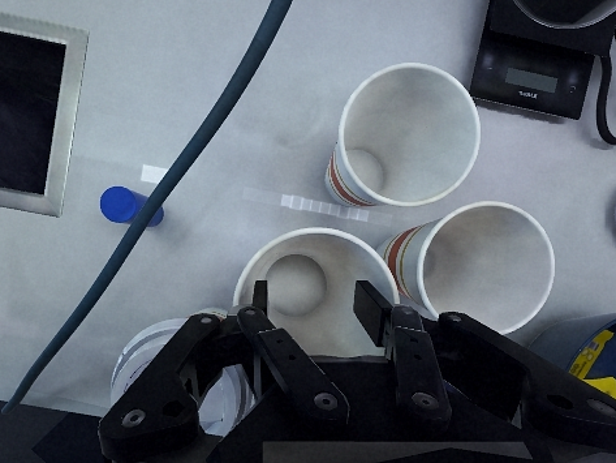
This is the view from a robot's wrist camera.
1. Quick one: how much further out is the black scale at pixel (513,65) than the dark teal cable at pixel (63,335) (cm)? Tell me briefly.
My estimate is 14.9 cm.
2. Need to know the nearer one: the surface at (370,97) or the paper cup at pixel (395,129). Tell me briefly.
Looks like the surface at (370,97).
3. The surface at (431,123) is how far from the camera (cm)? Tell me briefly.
That's 22.6 cm.
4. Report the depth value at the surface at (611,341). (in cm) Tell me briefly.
33.5 cm from the camera.
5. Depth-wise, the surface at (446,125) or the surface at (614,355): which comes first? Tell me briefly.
The surface at (446,125) is the nearer one.
